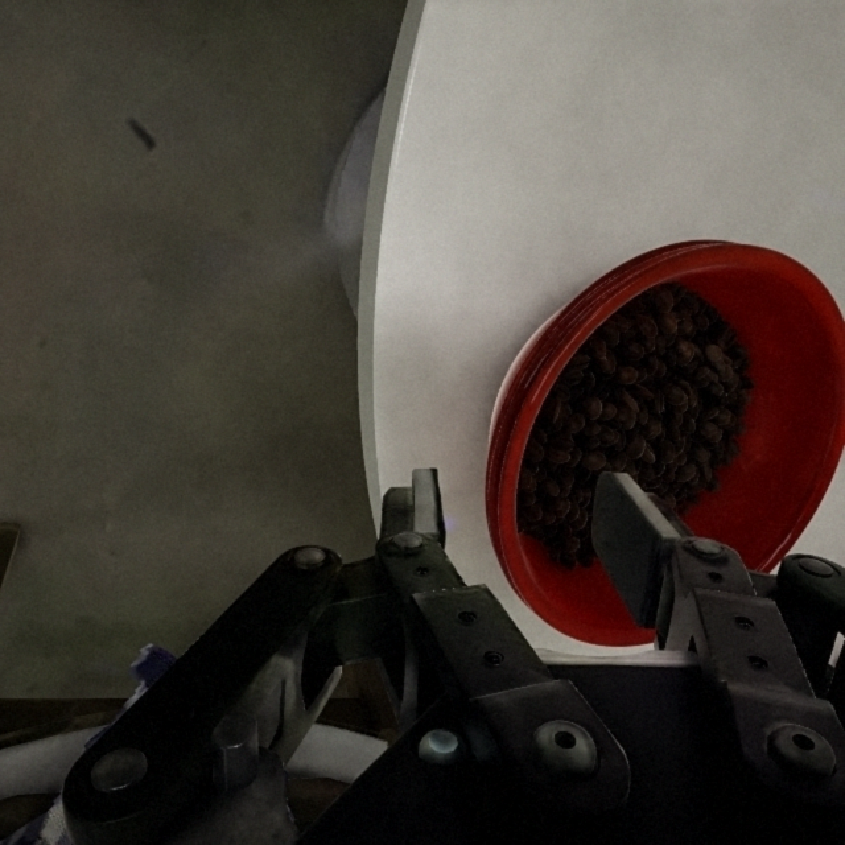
lateral correction for the red bowl located at (x=787, y=295)	right
Gripper-view vertical move to the red bowl located at (x=787, y=295)	up
the point at (x=629, y=67) offset from fingertips along pointing direction	5.3 in
required lateral move for the point at (x=629, y=67)	right
up-down alignment to the point at (x=629, y=67), tool frame	4.9 in up
hand move to the point at (x=817, y=215)	7.0 in right, 2.7 in up, 6.9 in forward
measured depth of the red bowl located at (x=787, y=295)	9.6 in
